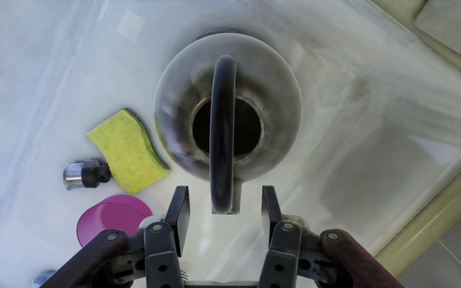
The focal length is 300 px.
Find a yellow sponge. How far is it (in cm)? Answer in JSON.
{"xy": [119, 142], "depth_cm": 43.2}
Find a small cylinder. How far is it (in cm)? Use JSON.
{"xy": [90, 179], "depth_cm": 43.8}
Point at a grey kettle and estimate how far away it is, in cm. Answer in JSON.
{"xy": [247, 97], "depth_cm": 30.1}
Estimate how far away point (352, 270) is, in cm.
11.2
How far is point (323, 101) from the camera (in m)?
0.433
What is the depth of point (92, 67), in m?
0.416
